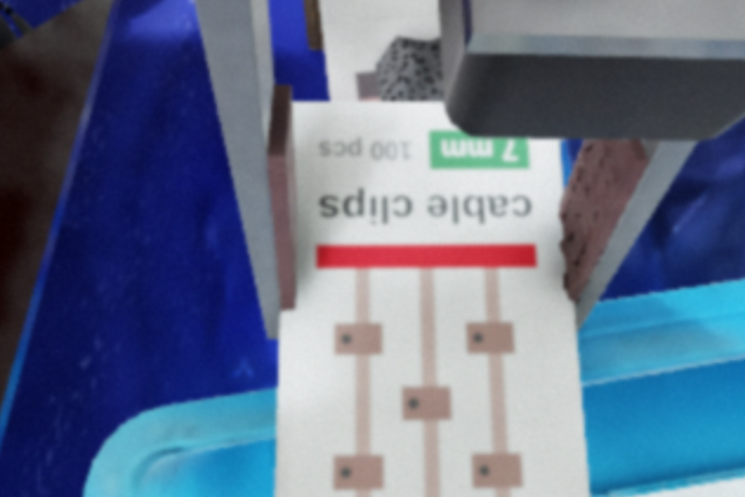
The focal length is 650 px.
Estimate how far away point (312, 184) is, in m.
0.143
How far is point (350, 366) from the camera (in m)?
0.133
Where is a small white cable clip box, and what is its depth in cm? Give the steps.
Location: (371, 370)
Opposite edges: (280, 322), (575, 322)
Apparent size = 575 - 280 = 295 px
True size ≈ 6.1 cm
Depth = focal length * true size / apparent size = 650 * 6.1 / 295 = 13.4 cm
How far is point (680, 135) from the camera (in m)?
0.052
